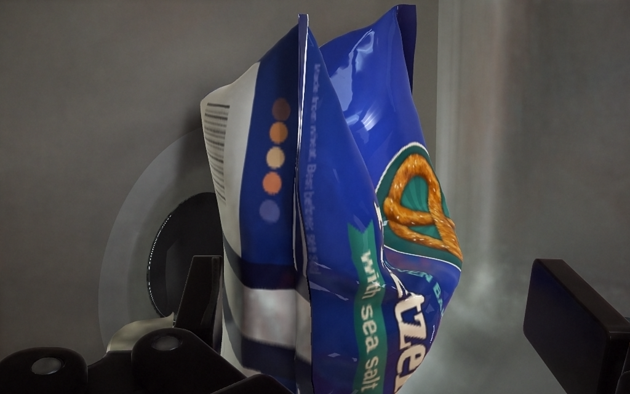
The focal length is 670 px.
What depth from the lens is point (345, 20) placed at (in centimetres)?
25.0

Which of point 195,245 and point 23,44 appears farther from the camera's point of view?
point 195,245

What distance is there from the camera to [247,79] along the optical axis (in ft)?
0.484

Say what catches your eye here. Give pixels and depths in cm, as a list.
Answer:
- snack packet (320, 244): 14.4 cm

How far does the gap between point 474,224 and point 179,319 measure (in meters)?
0.270

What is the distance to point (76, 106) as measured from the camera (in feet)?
0.527

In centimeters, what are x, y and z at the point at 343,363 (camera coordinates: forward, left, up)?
(15.3, -0.7, -3.8)

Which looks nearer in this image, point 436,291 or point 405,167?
point 436,291

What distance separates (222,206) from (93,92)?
0.043 metres

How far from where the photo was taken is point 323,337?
150 mm

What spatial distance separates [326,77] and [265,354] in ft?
0.209

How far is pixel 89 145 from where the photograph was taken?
0.166 m

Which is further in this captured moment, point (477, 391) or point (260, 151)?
point (477, 391)

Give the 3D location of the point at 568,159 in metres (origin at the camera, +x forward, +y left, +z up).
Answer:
(0.343, -0.131, 0.019)

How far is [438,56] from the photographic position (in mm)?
321

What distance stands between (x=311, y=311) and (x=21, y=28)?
88 millimetres

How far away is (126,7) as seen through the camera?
0.167 meters

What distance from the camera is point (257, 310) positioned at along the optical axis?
149 mm
